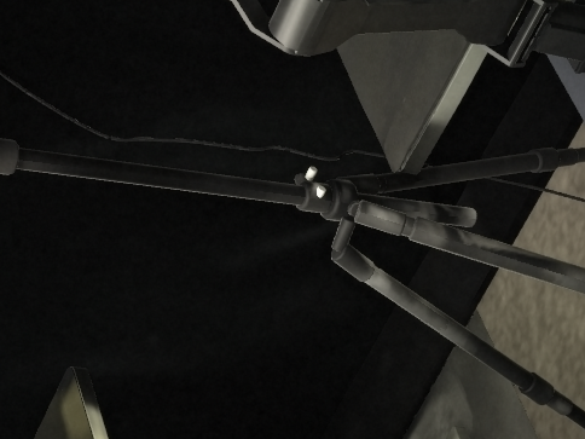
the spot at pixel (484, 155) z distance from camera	14 ft
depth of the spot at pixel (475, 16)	9 ft
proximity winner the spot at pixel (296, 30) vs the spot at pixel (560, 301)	The spot at pixel (296, 30)
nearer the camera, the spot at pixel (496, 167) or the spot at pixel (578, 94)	The spot at pixel (578, 94)
